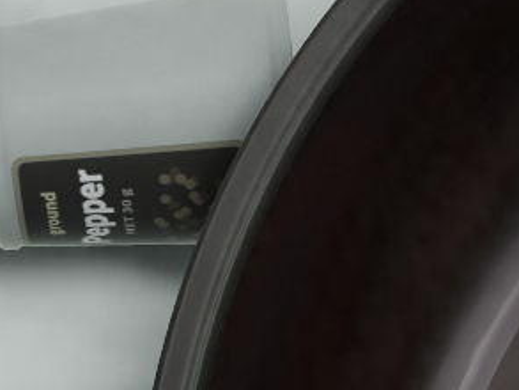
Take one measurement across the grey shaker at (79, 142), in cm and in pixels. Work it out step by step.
Actual size ≈ 3.7 cm
Endpoints: (59, 14), (96, 244)
Size in the image = √((96 - 59)² + (244 - 14)²) = 233 px
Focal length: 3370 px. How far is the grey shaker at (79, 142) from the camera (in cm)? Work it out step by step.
Depth = focal length · actual size / size in the image = 3370 · 3.7 / 233 = 53.5 cm
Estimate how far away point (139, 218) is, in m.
0.535
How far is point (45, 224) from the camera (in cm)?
53.7
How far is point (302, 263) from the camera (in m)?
0.521
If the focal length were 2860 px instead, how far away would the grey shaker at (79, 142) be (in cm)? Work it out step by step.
Depth = focal length · actual size / size in the image = 2860 · 3.7 / 233 = 45.4 cm
